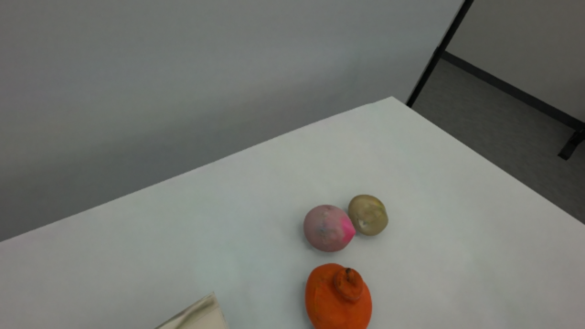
greater camera distance (the round tan food located at (366, 213), pixel (322, 302)): the round tan food located at (366, 213)
the orange located at (335, 307) to the round tan food located at (366, 213) dist: 16 cm
measured distance pixel (369, 210) to the pink round food located at (334, 238): 8 cm
pixel (338, 214) distance from lens: 42 cm
